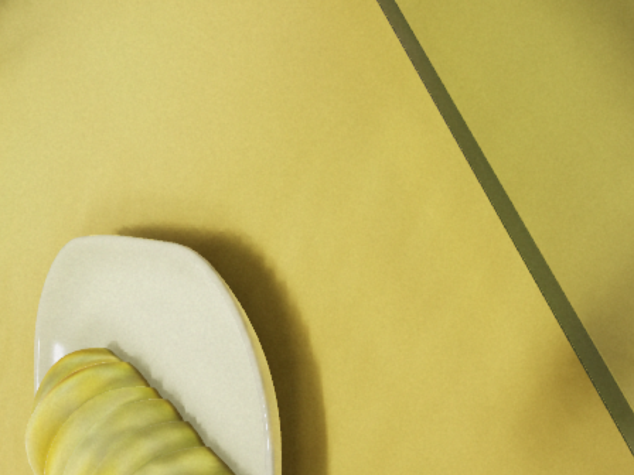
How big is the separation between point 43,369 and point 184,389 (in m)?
0.080

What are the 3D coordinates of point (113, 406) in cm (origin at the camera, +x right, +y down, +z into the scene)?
(-5.7, 4.8, 28.5)

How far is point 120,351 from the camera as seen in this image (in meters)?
0.318

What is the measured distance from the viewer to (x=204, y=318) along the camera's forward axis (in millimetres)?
272

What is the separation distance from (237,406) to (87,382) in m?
0.056

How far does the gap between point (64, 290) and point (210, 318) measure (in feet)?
0.269

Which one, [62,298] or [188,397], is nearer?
[188,397]

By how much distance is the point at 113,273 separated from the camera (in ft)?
1.009

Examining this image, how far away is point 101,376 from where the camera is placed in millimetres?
296

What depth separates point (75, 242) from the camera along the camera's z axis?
311 millimetres

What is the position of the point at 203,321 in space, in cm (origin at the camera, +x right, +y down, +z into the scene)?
(-3.1, 2.3, 27.4)

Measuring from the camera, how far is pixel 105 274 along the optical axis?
0.313m

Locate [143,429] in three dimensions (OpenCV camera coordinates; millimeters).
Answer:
(-47, 52, 275)

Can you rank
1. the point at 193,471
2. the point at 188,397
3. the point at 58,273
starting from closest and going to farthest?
the point at 193,471
the point at 188,397
the point at 58,273

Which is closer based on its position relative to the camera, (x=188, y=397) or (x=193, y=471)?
(x=193, y=471)

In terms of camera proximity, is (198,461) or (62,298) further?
(62,298)

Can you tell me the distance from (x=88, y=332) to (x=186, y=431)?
73mm

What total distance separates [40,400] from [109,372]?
0.027 meters

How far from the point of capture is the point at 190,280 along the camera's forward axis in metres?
0.268

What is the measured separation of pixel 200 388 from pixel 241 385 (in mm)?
22

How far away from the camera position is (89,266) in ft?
1.040

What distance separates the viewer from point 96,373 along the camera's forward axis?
298mm

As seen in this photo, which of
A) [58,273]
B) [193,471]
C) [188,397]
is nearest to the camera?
[193,471]
